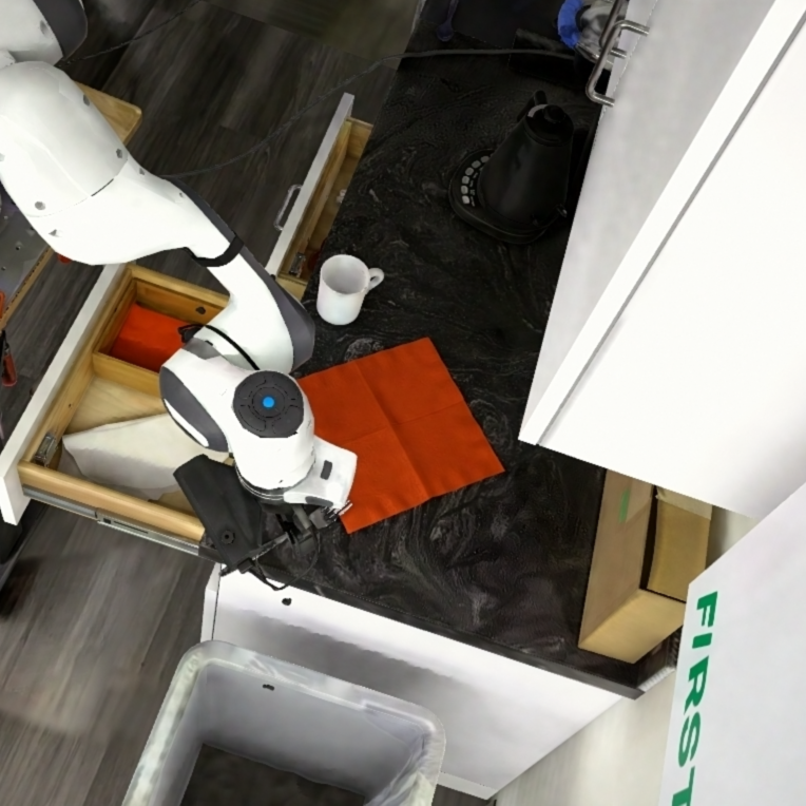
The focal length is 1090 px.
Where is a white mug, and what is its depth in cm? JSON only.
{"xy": [338, 285], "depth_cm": 164.3}
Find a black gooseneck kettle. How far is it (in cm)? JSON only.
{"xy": [524, 179], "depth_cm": 168.3}
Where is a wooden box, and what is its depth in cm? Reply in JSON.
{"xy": [184, 304], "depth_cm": 171.5}
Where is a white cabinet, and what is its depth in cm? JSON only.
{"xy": [612, 245], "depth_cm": 88.8}
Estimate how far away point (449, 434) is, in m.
1.571
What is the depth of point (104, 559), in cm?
225.7
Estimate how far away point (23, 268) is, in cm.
152.8
